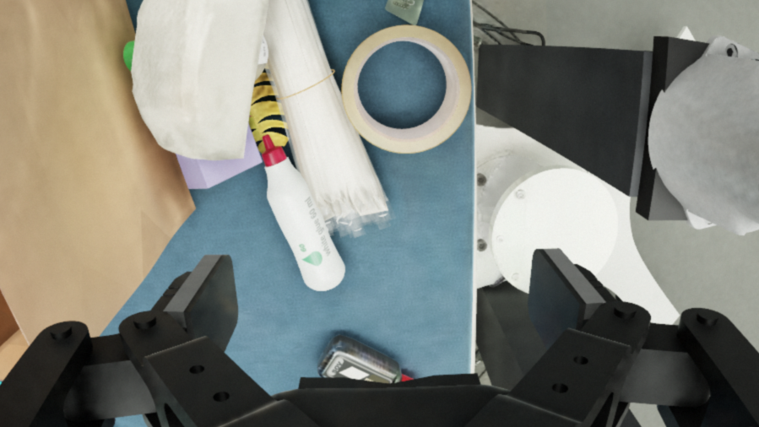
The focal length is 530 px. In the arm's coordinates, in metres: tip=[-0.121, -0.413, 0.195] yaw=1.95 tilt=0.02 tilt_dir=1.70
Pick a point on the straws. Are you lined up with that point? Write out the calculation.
Straws: pixel (332, 154)
Going straight down, the gripper lands at: (368, 132)
Offset right in the picture ≈ -0.029 m
Offset up in the picture ≈ -0.020 m
Picture right, in the arm's axes = (cos(yaw), sin(yaw)) = (cos(1.95), sin(1.95)) = (-0.370, 0.929)
Picture up, in the arm's axes = (-sin(yaw), cos(yaw)) = (-0.929, -0.370)
Move = offset right × picture right + offset up × picture up = -0.029 × (-0.370, 0.929) + (-0.020) × (-0.929, -0.370) = (0.029, -0.020) m
Target = tip + move = (-0.121, -0.413) + (0.029, -0.020) = (-0.092, -0.433) m
Length of the move = √(0.029² + (-0.020)²) = 0.035 m
Lined up (within 0.02 m)? 0.035 ≥ 0.02, so no
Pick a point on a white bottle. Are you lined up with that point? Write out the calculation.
White bottle: pixel (306, 233)
Going straight down, the gripper lands at: (368, 132)
Offset right in the picture ≈ -0.053 m
Offset up in the picture ≈ -0.083 m
Picture right, in the arm's axes = (cos(yaw), sin(yaw)) = (cos(1.95), sin(1.95)) = (-0.370, 0.929)
Picture up, in the arm's axes = (-sin(yaw), cos(yaw)) = (-0.929, -0.370)
Move = offset right × picture right + offset up × picture up = -0.053 × (-0.370, 0.929) + (-0.083) × (-0.929, -0.370) = (0.097, -0.019) m
Target = tip + move = (-0.121, -0.413) + (0.097, -0.019) = (-0.024, -0.432) m
Length of the move = √(0.097² + (-0.019)²) = 0.099 m
Lined up (within 0.02 m)? 0.099 ≥ 0.02, so no
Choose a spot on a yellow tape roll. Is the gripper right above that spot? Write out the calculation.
Yellow tape roll: pixel (452, 101)
Going straight down, the gripper lands at: (368, 132)
Offset right in the picture ≈ 0.065 m
Offset up in the picture ≈ 0.022 m
Picture right, in the arm's axes = (cos(yaw), sin(yaw)) = (cos(1.95), sin(1.95)) = (-0.370, 0.929)
Picture up, in the arm's axes = (-sin(yaw), cos(yaw)) = (-0.929, -0.370)
Move = offset right × picture right + offset up × picture up = 0.065 × (-0.370, 0.929) + 0.022 × (-0.929, -0.370) = (-0.044, 0.052) m
Target = tip + move = (-0.121, -0.413) + (-0.044, 0.052) = (-0.165, -0.361) m
Length of the move = √((-0.044)² + 0.052²) = 0.068 m
Lined up (within 0.02 m)? 0.068 ≥ 0.02, so no
